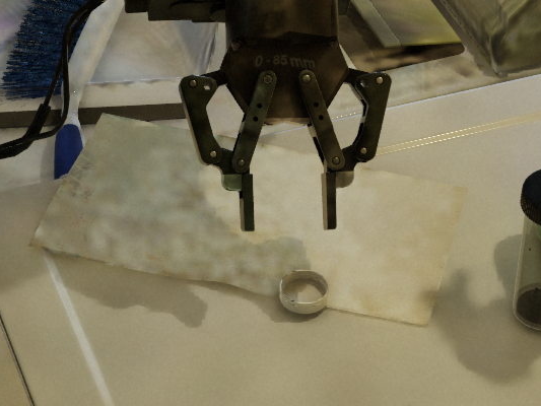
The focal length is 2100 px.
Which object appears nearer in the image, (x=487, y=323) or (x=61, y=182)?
(x=487, y=323)

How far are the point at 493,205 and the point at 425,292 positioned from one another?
10.7cm

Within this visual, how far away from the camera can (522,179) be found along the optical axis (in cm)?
151.5

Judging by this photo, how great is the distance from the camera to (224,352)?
1.379 metres

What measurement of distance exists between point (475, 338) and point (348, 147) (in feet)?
0.501

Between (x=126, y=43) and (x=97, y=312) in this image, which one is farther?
(x=126, y=43)

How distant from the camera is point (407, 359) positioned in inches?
54.18

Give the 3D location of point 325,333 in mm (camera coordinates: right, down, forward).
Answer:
(36, 87, 1394)

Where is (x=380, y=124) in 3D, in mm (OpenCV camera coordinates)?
(72, -52, 1374)

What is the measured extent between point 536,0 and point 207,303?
0.458m

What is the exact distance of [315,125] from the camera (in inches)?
53.80

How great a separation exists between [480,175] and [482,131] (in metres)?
0.050

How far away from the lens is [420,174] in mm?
1518

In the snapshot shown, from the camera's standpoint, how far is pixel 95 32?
1.720m

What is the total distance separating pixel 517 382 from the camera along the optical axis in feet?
4.470

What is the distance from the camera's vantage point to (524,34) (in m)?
1.728

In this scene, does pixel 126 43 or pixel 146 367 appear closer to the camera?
pixel 146 367

